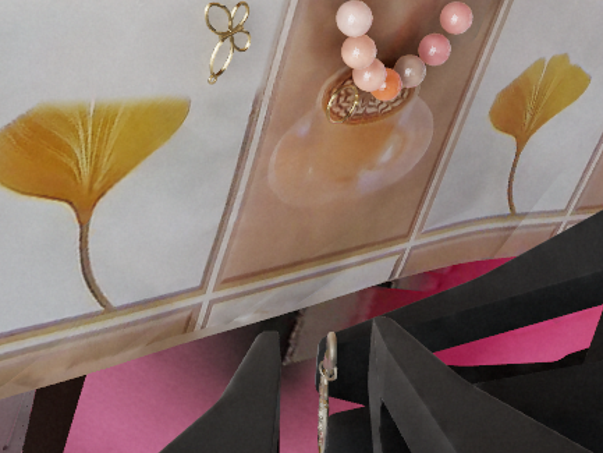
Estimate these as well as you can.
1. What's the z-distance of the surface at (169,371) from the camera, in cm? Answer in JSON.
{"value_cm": 59.9}
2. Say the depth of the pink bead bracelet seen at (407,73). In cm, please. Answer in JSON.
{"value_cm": 28.1}
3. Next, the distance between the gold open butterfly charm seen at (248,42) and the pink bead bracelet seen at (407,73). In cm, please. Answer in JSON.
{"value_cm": 6.4}
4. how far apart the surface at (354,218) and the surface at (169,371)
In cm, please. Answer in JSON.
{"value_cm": 31.3}
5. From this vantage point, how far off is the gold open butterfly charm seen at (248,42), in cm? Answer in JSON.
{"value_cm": 23.6}
